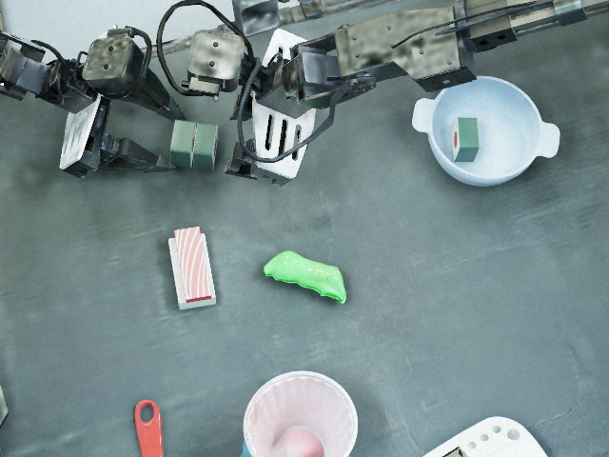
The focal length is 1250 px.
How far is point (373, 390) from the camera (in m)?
1.247
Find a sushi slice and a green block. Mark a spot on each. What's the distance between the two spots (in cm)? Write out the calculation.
Sushi slice: pixel (206, 152), depth ~ 129.8 cm
Green block: pixel (466, 152), depth ~ 132.5 cm
Difference across the image ~ 27.3 cm
Depth difference = 132.5 - 129.8 = 2.7 cm
Total distance = sqrt(difference across the image**2 + depth difference**2) = sqrt(27.3**2 + 2.7**2) = 27.4 cm
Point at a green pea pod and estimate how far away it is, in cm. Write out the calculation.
Position in the image: (323, 280)
Edge pixels: (270, 259), (343, 285)
Apparent size = sqrt((343 - 270)**2 + (285 - 259)**2) = 77 px
Actual size ~ 7.8 cm
Distance = focal length * actual size / apparent size = 1250 * 7.8 / 77 = 126.6 cm
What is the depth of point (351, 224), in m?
1.316
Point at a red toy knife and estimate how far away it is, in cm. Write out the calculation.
Position in the image: (151, 430)
Edge pixels: (137, 429), (161, 427)
Apparent size = sqrt((161 - 137)**2 + (429 - 427)**2) = 24 px
Actual size ~ 2.4 cm
Distance = focal length * actual size / apparent size = 1250 * 2.4 / 24 = 125.0 cm
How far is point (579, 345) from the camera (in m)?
1.278
